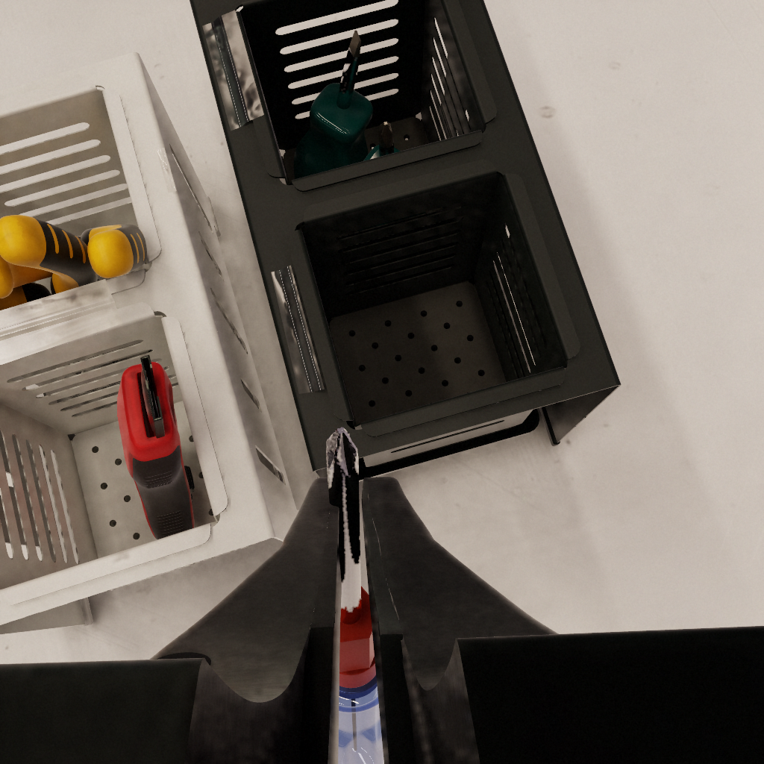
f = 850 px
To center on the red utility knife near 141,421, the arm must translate left.
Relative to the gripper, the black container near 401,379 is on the right.
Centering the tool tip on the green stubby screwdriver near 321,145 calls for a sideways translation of one centimetre to the left.
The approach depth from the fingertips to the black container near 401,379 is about eighteen centimetres.
